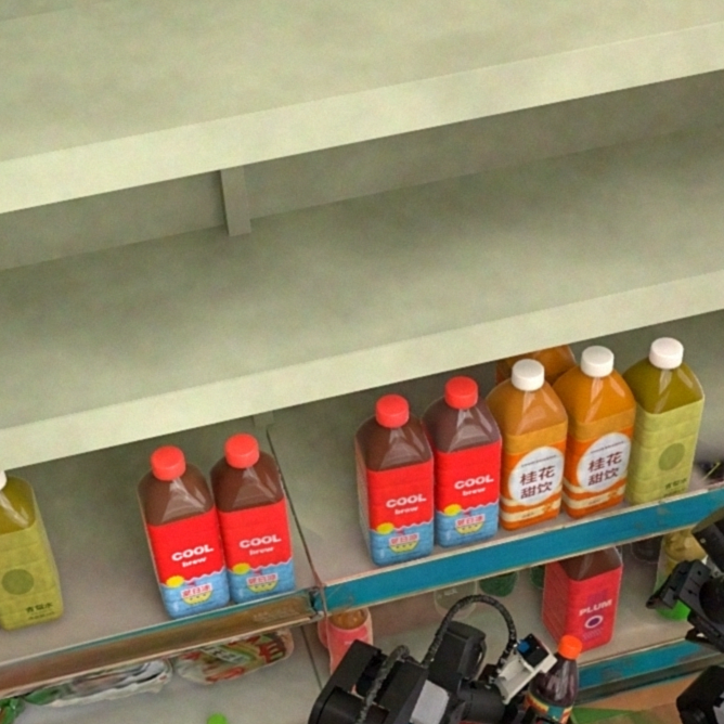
(1) Please report the distance between the lens and the big red drink bottle near 253,512.
1) 2.6 ft
2) 5.1 ft
Solution: 2
(2) Which is farther out, pixel 177,48 or pixel 674,456?
1) pixel 674,456
2) pixel 177,48
Solution: 1
(3) How far does the big red drink bottle near 253,512 sit from the big olive green bottle near 658,460?
1) 0.6 ft
2) 0.9 ft
3) 1.2 ft
4) 1.8 ft
Solution: 4
(4) Pixel 619,318 closer than 3.7 ft to the lens?
1) No
2) Yes
Solution: 1
